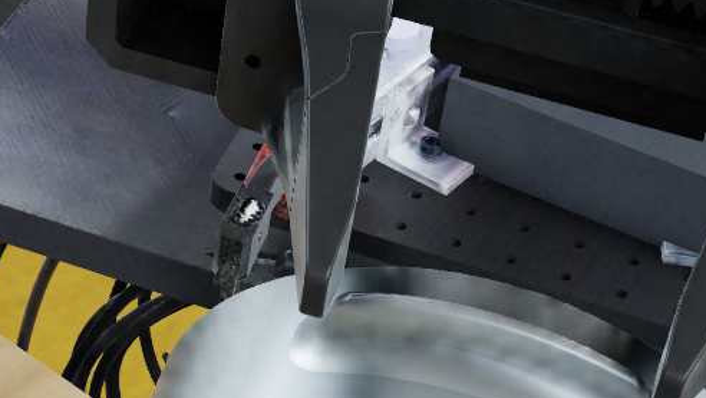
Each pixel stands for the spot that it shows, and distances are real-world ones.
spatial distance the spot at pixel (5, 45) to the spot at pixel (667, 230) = 332 mm
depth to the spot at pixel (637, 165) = 1074 mm
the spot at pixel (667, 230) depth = 1085 mm
